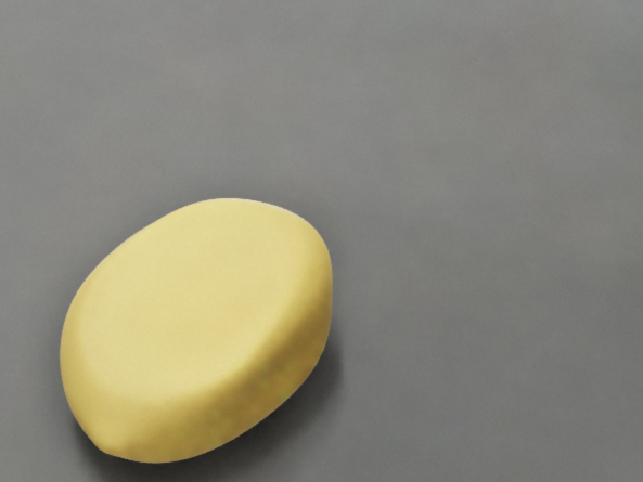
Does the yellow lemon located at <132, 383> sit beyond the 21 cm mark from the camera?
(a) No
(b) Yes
b
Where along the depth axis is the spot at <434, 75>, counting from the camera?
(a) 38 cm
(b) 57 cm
b
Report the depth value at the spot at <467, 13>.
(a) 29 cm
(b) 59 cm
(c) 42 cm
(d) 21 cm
b
